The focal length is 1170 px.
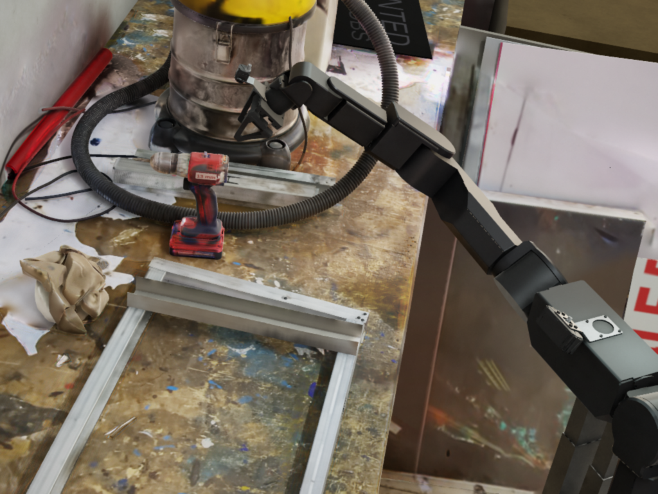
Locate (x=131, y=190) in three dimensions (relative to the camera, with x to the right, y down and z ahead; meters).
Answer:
(-0.445, -0.128, 2.625)

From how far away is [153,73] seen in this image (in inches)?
115.62

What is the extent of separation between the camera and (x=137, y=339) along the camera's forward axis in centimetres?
223.3

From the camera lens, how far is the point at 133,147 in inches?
108.83

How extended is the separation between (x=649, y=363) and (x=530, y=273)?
0.298m

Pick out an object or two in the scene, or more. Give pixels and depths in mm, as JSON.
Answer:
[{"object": "red cordless drill", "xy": [192, 231], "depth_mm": 2426}, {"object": "beige cloth rag", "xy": [72, 290], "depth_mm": 2198}, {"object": "metal track", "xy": [306, 334], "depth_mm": 2186}]

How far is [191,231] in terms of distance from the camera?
2.427 meters

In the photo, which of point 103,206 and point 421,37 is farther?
point 421,37

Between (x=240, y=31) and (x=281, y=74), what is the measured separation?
19.8cm

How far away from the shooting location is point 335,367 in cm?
216.5

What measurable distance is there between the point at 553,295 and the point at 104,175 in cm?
107.0

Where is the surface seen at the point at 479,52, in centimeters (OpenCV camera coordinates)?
(39.5, -51.2, 307.3)

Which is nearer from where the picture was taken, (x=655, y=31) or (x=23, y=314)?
(x=23, y=314)

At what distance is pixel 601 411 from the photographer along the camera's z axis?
2079 mm

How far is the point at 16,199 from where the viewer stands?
2.529 metres

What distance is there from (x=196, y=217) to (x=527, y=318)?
28.54 inches

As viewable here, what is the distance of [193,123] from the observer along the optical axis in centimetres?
267.6

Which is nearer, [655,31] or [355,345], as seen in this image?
[355,345]
